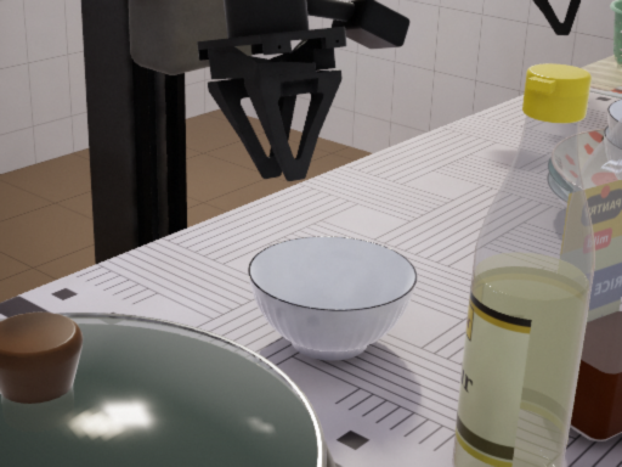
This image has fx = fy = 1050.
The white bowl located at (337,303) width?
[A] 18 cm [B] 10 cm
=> [B] 10 cm
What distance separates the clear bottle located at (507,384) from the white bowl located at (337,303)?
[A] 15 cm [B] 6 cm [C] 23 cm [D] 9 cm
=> [C] 23 cm
